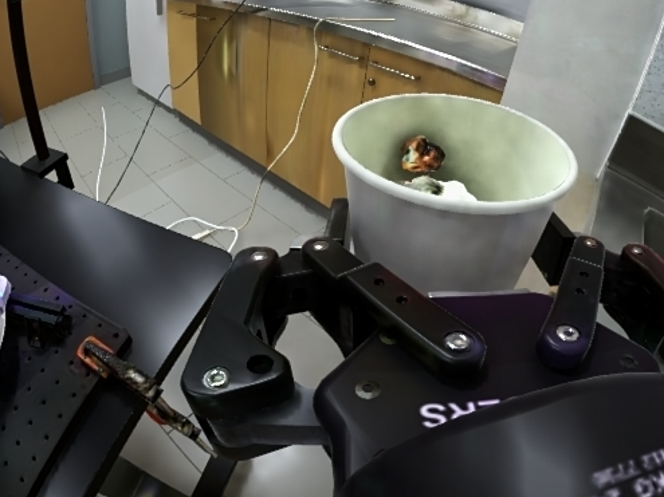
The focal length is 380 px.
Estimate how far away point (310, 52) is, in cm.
123.8
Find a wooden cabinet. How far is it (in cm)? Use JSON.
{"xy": [236, 118], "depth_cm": 169.0}
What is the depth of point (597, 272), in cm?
9.5
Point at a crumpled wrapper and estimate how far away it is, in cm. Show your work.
Location: (420, 157)
Endpoints: (404, 154), (444, 154)
Size in pixels = 444 − 404 = 40 px
Actual size ≈ 1.8 cm
Depth = focal length × actual size / size in pixels = 380 × 1.8 / 40 = 17.1 cm
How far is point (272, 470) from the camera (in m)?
0.823
